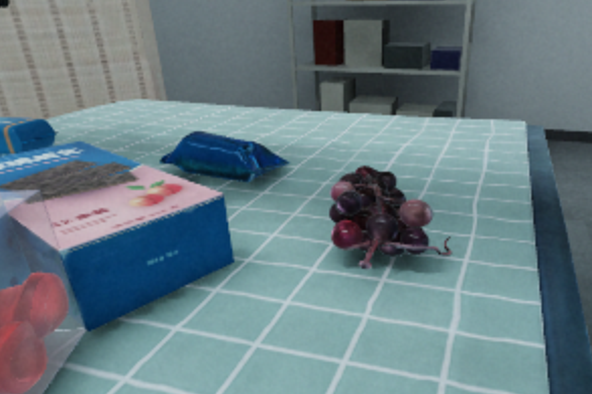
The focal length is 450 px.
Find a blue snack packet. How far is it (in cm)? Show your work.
Position in the image: (207, 156)
Endpoints: (175, 149), (280, 166)
Size in pixels = √((280 - 175)² + (166 - 149)²) = 106 px
Actual size ≈ 10.7 cm
Depth = focal length × actual size / size in pixels = 450 × 10.7 / 106 = 45.4 cm
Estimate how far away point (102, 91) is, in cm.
100.2
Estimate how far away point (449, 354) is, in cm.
22.7
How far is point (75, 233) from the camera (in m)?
0.238
